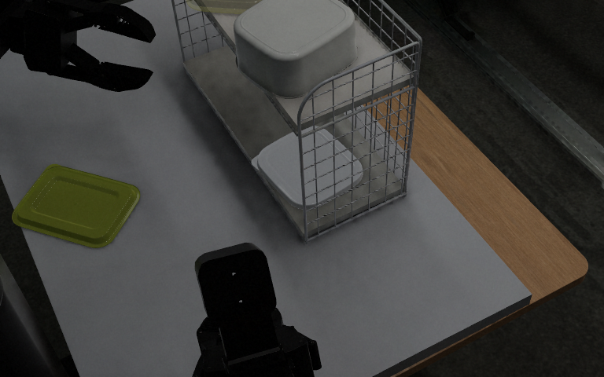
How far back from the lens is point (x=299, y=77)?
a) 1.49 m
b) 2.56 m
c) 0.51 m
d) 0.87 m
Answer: d)
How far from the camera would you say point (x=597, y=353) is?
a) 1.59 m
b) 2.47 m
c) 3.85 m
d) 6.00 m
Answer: a)
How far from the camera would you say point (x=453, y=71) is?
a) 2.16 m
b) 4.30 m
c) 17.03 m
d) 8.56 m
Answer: a)
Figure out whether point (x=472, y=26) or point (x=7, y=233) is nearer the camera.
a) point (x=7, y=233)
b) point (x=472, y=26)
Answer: a)
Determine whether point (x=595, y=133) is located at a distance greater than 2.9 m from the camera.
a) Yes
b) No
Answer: b)
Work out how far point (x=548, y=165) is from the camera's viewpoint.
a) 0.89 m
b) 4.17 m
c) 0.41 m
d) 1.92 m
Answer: d)
